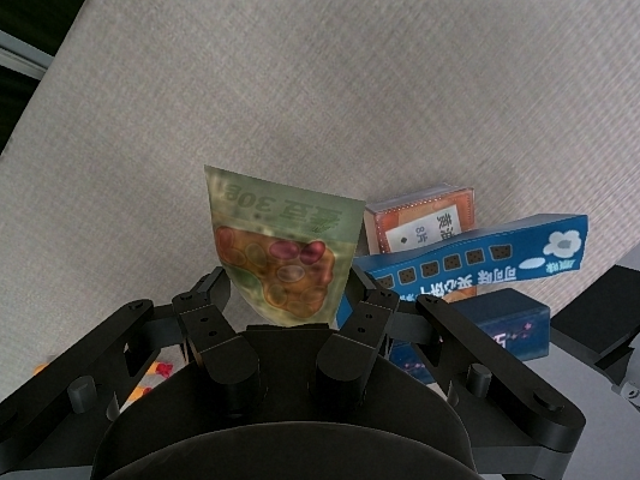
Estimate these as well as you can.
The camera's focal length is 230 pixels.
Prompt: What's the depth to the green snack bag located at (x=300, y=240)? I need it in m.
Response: Depth: 0.125 m.

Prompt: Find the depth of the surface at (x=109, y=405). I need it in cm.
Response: That's 5.6 cm.

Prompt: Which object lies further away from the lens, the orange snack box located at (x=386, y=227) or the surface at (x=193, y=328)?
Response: The orange snack box located at (x=386, y=227), by depth.

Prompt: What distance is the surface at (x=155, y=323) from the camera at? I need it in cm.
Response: Its depth is about 8.8 cm.

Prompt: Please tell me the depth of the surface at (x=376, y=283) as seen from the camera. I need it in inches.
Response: I'd say 5.2 in.

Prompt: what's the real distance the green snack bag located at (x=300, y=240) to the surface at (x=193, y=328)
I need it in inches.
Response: 2.7 in

